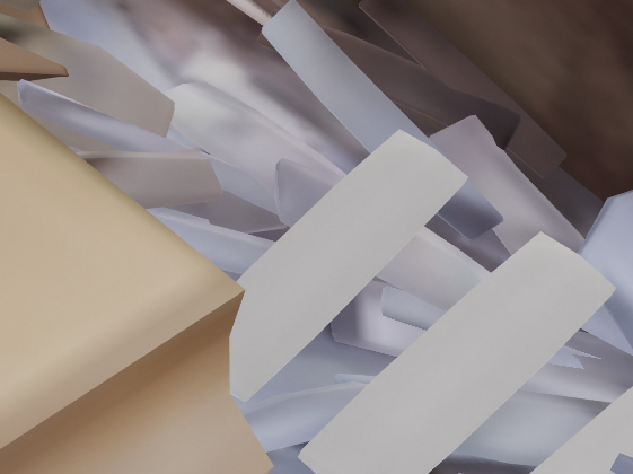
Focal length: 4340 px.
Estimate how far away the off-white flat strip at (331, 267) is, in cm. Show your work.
Actual span ≈ 1.6 cm
Opposite edges: (291, 226), (357, 293)
Span in the image = √((357 - 291)² + (293 - 226)²) = 94 px
Depth = focal length × actual span / span in the image = 4340 × 1.6 / 94 = 73.9 cm
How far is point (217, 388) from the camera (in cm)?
32.9
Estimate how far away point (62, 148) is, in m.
0.33
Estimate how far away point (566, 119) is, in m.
0.81
